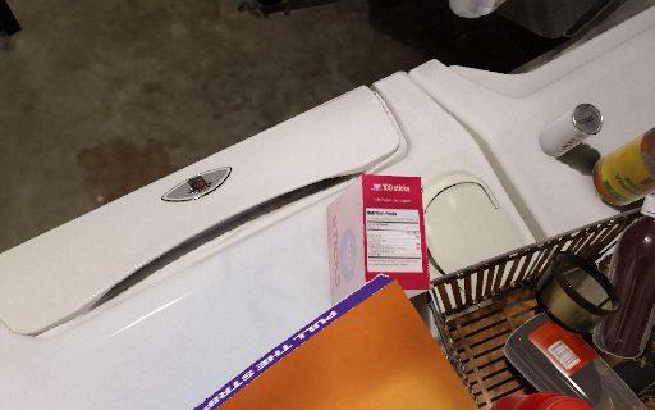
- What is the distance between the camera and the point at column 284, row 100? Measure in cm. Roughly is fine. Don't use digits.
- One hundred ninety-four centimetres
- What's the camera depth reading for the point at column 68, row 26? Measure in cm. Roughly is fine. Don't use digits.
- One hundred eighty-six centimetres
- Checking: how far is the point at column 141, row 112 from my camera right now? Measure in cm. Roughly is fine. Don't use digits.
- One hundred eighty-five centimetres
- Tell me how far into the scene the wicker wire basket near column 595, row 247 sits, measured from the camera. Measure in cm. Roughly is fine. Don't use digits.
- Ninety-three centimetres
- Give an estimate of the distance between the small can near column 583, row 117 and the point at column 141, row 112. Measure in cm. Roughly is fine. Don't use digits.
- One hundred twenty centimetres
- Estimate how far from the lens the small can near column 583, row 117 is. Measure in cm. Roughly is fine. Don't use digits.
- Ninety-three centimetres
